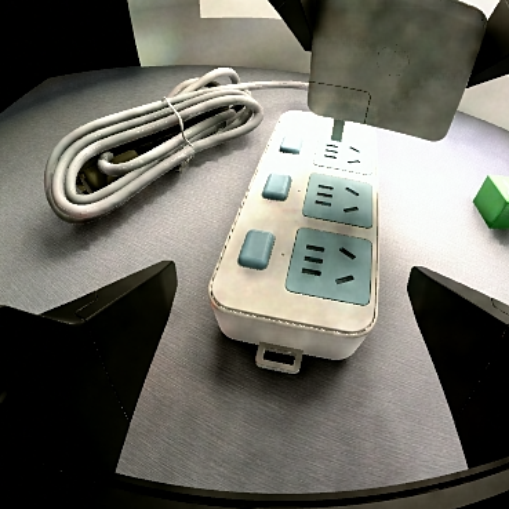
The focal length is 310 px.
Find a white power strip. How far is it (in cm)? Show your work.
Pixel: (317, 220)
Edges: (230, 228), (379, 260)
Apparent size = √((379 - 230)² + (260 - 228)²) = 152 px
True size ≈ 6.8 cm
Distance from the camera = focal length · true size / apparent size = 310 · 6.8 / 152 = 13.9 cm
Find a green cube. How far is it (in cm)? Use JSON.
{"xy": [500, 200], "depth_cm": 17.6}
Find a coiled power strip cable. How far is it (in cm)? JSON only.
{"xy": [185, 127], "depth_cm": 22.0}
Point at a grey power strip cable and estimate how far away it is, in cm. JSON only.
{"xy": [264, 86], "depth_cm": 24.7}
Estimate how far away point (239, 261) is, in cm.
12.8
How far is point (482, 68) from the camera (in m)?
0.093
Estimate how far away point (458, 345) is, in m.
0.077
